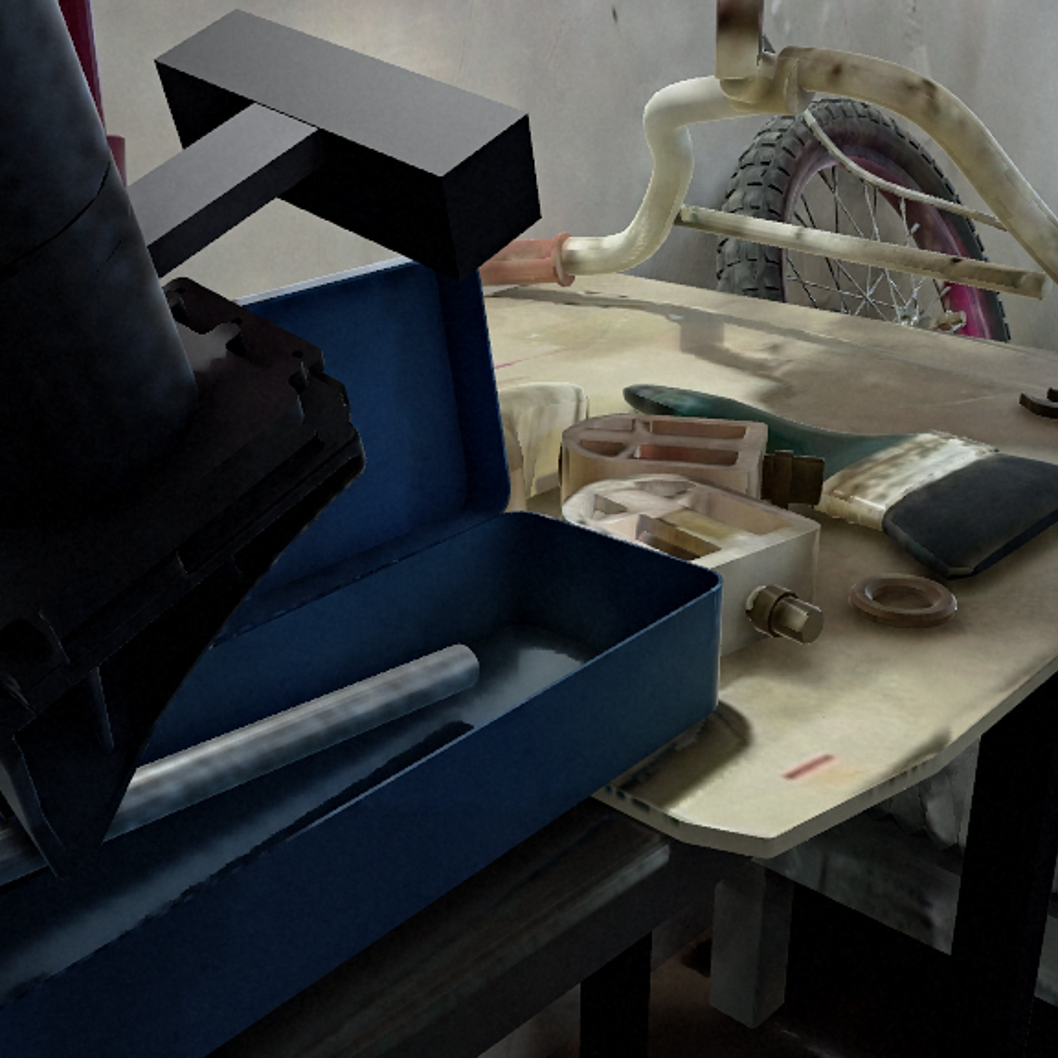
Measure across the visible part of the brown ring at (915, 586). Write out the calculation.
Actual size ≈ 3.6 cm
Edge pixels: (848, 600), (954, 600)
Size in the image = 954 − 848 = 106 px
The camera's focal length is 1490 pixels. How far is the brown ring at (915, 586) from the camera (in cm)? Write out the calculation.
Depth = focal length × actual size ÷ size in the image = 1490 × 3.6 ÷ 106 = 50.6 cm
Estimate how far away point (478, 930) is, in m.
0.380
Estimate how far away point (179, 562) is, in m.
0.297
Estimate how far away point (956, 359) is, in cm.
79.6
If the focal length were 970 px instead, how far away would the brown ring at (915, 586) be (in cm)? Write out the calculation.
Depth = focal length × actual size ÷ size in the image = 970 × 3.6 ÷ 106 = 32.9 cm
